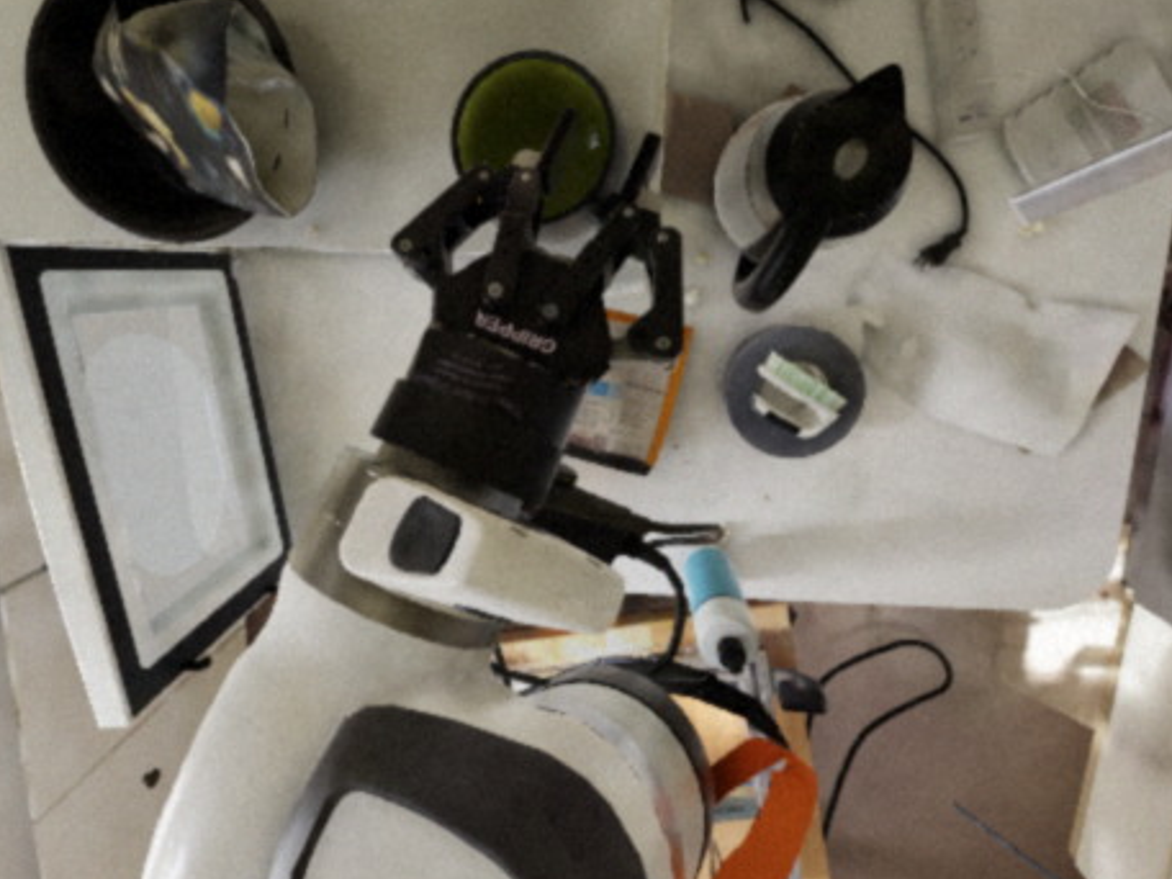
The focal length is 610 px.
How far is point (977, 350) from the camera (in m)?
0.704
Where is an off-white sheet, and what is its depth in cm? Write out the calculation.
Location: (980, 353)
Endpoints: (881, 324), (1099, 386)
Apparent span = √((1099 − 881)² + (386 − 324)²) = 227 px
True span ≈ 25.3 cm
Depth = focal length × true span / apparent span = 610 × 25.3 / 227 = 68.0 cm
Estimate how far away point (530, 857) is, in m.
0.153
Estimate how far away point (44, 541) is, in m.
0.516
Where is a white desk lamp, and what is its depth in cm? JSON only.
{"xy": [1067, 127], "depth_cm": 65.9}
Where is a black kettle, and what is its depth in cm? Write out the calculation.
Location: (808, 170)
Endpoints: (730, 236), (904, 100)
Apparent span = √((904 − 730)² + (236 − 100)²) = 221 px
True span ≈ 19.0 cm
Depth = focal length × true span / apparent span = 610 × 19.0 / 221 = 52.4 cm
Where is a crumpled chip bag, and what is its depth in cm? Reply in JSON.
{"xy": [217, 65], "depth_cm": 32.5}
